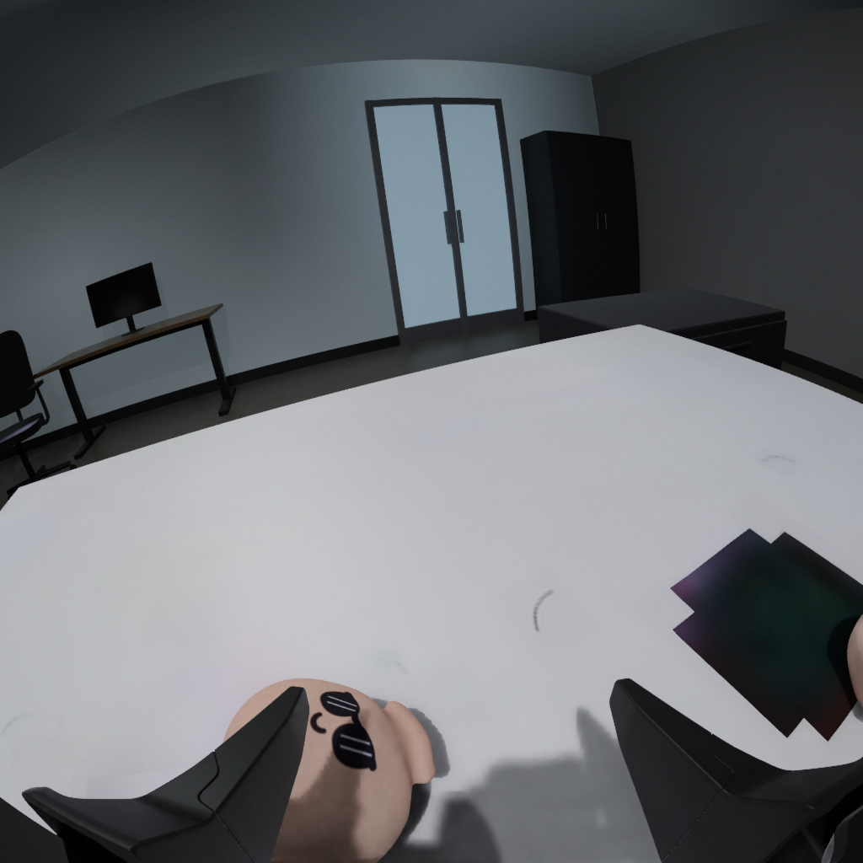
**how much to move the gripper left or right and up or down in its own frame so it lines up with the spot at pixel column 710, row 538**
It's 207mm to the right and 42mm down.

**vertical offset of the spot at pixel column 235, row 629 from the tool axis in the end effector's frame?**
It's 95mm down in the gripper's frame.

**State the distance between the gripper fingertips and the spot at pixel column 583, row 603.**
I estimate 181mm.

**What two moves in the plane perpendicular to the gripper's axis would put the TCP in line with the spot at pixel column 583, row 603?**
You'd move 91mm to the right and 65mm down.

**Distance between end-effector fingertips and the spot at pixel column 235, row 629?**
Something like 229mm.

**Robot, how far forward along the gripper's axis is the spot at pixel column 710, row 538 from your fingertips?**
Around 173mm forward.

